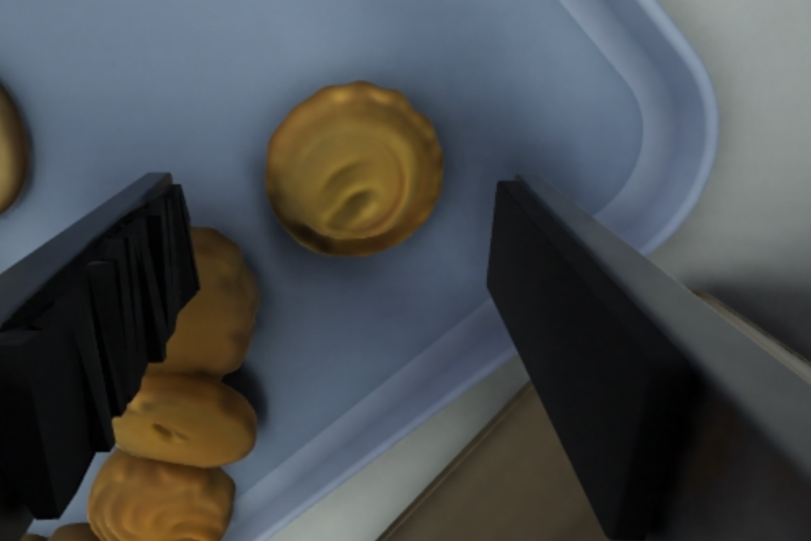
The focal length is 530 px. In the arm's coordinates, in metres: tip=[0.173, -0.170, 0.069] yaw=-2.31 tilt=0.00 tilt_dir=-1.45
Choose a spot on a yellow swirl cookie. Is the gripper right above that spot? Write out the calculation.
Yellow swirl cookie: pixel (377, 165)
Going straight down, the gripper lands at: (344, 182)
Offset right in the image: about 0.007 m
Offset up in the image: about 0.004 m
Image right, in the arm's axes = (cos(yaw), sin(yaw)) = (cos(-2.31), sin(-2.31)) = (-0.674, -0.739)
Image up, in the arm's axes = (-sin(yaw), cos(yaw)) = (0.739, -0.674)
Move = offset right * image right + offset up * image up = 0.007 * (-0.674, -0.739) + 0.004 * (0.739, -0.674) = (-0.002, -0.008) m
New position = tip + move = (0.173, -0.170) + (-0.002, -0.008) = (0.171, -0.178) m
Length of the move = sqrt((-0.002)^2 + (-0.008)^2) = 0.008 m
Lined up (within 0.02 m)? 0.008 < 0.02, so yes
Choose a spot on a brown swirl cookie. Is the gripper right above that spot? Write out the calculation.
Brown swirl cookie: pixel (148, 525)
Going straight down, the gripper lands at: (344, 182)
Offset right in the image: about -0.054 m
Offset up in the image: about -0.099 m
Image right, in the arm's axes = (cos(yaw), sin(yaw)) = (cos(-2.31), sin(-2.31)) = (-0.674, -0.739)
Image up, in the arm's axes = (-sin(yaw), cos(yaw)) = (0.739, -0.674)
Move = offset right * image right + offset up * image up = -0.054 * (-0.674, -0.739) + (-0.099) * (0.739, -0.674) = (-0.037, 0.107) m
New position = tip + move = (0.173, -0.170) + (-0.037, 0.107) = (0.136, -0.063) m
Length of the move = sqrt((-0.037)^2 + 0.107^2) = 0.113 m
Lined up (within 0.02 m)? 0.113 >= 0.02, so no
